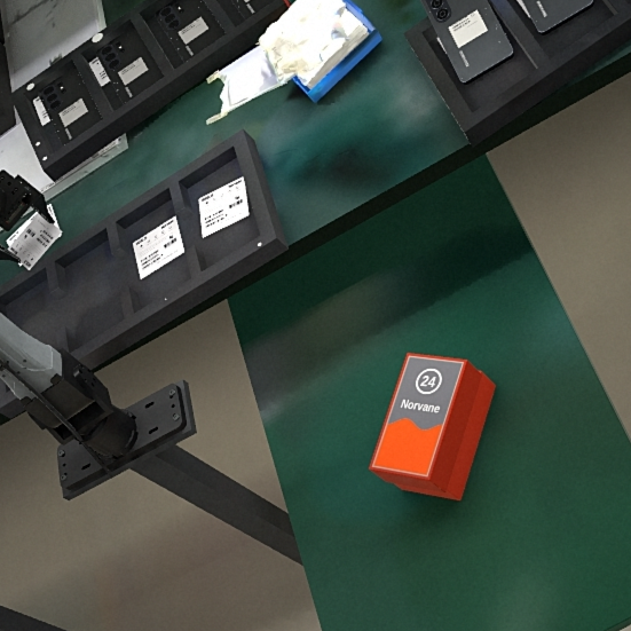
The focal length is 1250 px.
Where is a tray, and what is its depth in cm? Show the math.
Pixel: (166, 54)
Endpoints: (29, 139), (231, 0)
Size in the image = sqrt((231 - 29)^2 + (139 - 0)^2) = 245 px
Physical size ≈ 38.8 cm
Distance = focal length * physical size / size in the image = 1250 * 38.8 / 245 = 198.0 cm
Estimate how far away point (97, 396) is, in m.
1.55
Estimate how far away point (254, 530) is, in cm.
187.7
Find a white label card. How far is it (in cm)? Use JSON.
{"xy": [39, 242], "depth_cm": 179.0}
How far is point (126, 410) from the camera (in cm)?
163.6
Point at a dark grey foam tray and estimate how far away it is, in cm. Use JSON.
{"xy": [99, 278], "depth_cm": 182.3}
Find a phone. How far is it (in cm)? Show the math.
Pixel: (473, 32)
Endpoints: (438, 37), (492, 9)
Size in the image = sqrt((492 - 438)^2 + (37 - 9)^2) = 61 px
Physical size ≈ 7.9 cm
Distance = focal length * physical size / size in the image = 1250 * 7.9 / 61 = 161.9 cm
